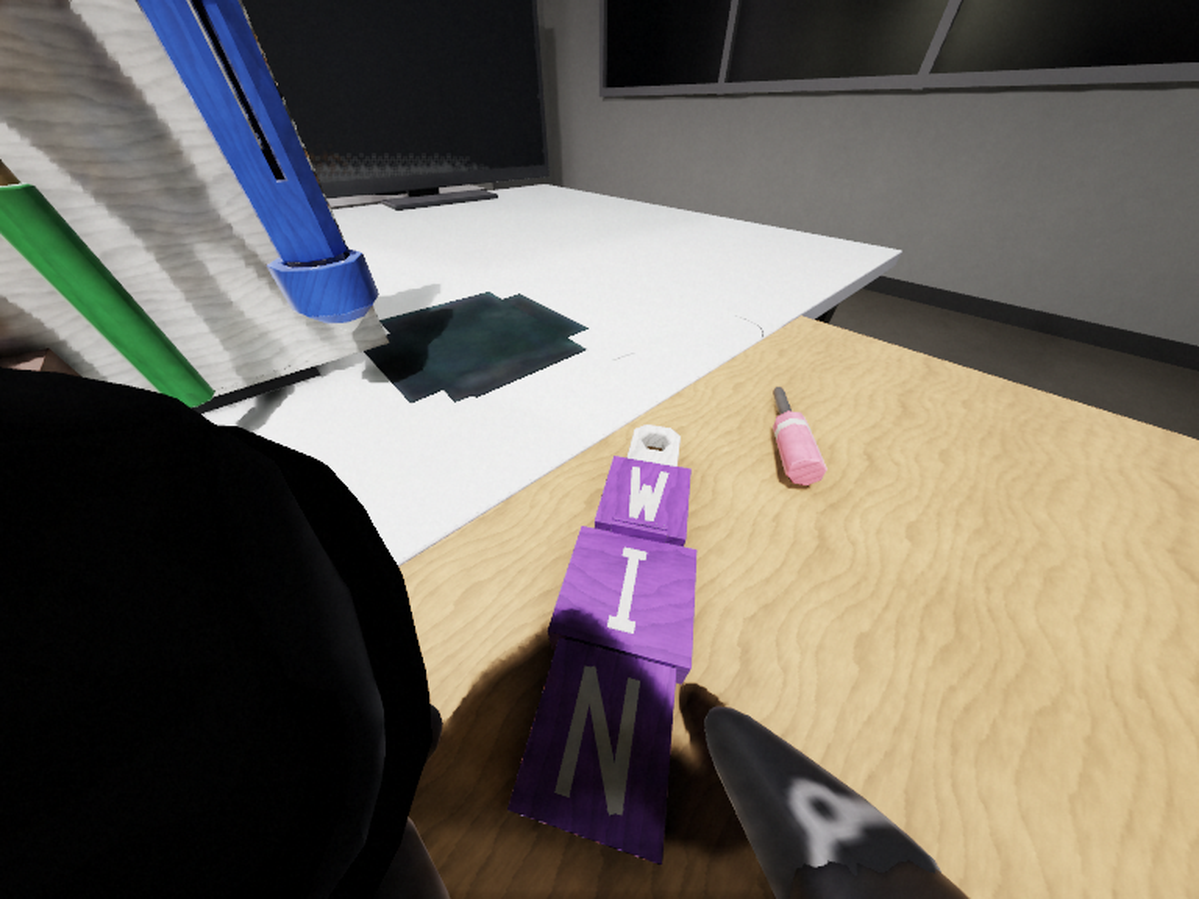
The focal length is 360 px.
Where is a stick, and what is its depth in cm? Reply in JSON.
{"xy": [119, 314], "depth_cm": 13.8}
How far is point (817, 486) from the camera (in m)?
0.167
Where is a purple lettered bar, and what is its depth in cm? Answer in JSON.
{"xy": [615, 640], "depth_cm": 10.3}
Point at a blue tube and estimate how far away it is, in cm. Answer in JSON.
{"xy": [284, 216], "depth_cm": 15.2}
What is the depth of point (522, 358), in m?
0.252
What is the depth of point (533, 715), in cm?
10.3
